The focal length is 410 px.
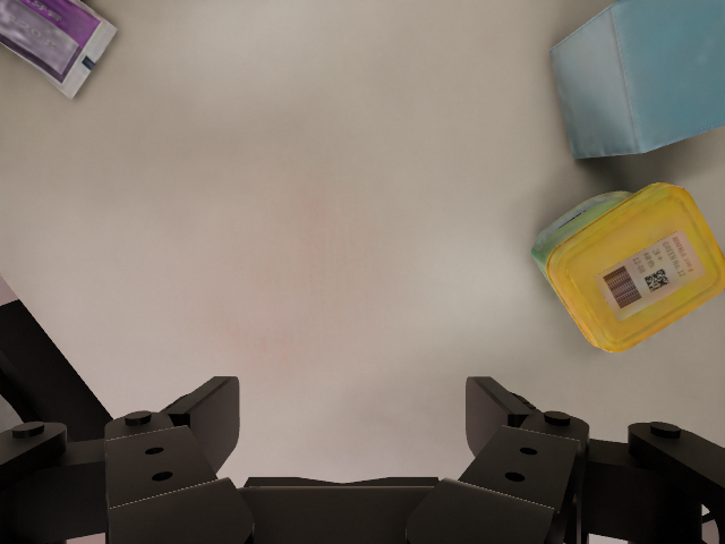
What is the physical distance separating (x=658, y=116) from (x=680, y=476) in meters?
0.191

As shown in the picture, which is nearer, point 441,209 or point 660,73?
point 660,73

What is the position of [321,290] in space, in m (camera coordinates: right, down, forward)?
(-0.029, 0.013, 0.289)

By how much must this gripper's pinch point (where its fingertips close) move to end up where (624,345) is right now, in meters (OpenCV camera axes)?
(0.152, -0.002, 0.102)

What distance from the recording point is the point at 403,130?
0.871 ft

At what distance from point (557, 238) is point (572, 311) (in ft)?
0.157

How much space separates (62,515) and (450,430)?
27.6 cm

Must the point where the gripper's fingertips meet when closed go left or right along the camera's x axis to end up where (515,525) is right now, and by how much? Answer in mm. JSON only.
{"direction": "right", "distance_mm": 18}

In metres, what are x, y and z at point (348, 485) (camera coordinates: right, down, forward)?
(-0.002, 0.034, 0.065)

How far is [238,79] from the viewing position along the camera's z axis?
10.20 inches

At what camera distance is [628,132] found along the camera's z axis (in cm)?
20.6

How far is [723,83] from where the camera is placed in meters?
0.194

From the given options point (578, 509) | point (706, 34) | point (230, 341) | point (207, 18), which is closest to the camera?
point (578, 509)

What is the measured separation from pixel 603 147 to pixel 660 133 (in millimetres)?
33

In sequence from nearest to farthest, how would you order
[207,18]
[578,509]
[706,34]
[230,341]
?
[578,509], [706,34], [207,18], [230,341]

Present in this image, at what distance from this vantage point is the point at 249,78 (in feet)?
0.850

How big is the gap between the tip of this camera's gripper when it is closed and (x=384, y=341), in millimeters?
166

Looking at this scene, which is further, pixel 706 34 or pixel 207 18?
pixel 207 18

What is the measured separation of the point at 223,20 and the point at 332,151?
0.100 metres

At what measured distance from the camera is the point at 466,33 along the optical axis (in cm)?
25.3

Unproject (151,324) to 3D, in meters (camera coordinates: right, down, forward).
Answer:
(-0.151, 0.038, 0.295)

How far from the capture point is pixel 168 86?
260 mm

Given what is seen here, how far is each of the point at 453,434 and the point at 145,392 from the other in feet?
0.766

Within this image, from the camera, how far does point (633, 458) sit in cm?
8.1

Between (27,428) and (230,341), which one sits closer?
(27,428)

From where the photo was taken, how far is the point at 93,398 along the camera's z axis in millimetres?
354

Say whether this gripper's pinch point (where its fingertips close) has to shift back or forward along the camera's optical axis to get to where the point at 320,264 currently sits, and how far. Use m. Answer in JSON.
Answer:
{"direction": "forward", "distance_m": 0.152}
